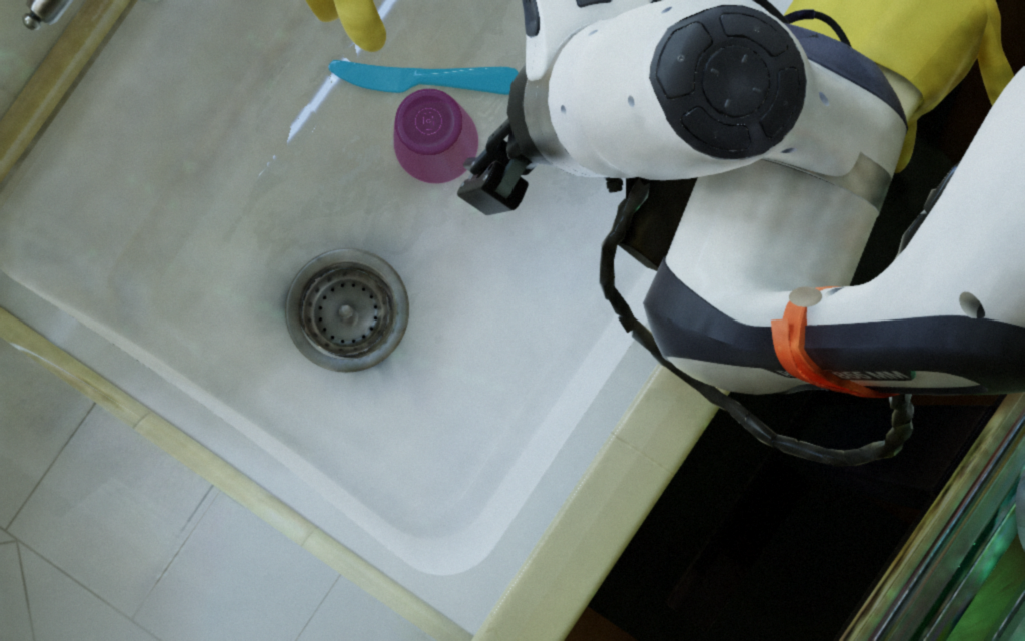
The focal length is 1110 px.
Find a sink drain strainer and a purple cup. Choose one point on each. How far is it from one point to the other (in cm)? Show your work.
Sink drain strainer: pixel (344, 312), depth ~ 101.0 cm
Purple cup: pixel (443, 151), depth ~ 93.2 cm
Difference across the image ~ 16.4 cm
Depth difference = 101.0 - 93.2 = 7.8 cm
Straight-line distance = sqrt(difference across the image**2 + depth difference**2) = sqrt(16.4**2 + 7.8**2) = 18.2 cm
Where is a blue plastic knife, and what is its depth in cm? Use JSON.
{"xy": [398, 81], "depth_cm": 101.4}
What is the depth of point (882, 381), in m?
0.478
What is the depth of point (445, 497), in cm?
99.0
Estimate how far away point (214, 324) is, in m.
1.004
